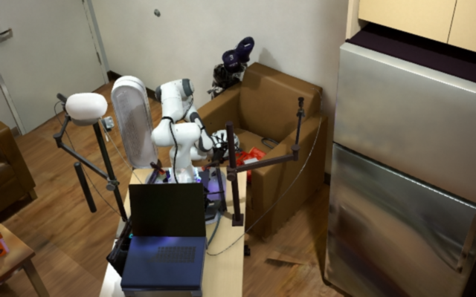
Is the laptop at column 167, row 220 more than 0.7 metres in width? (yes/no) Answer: No
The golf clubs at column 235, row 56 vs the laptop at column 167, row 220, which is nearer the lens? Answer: The laptop
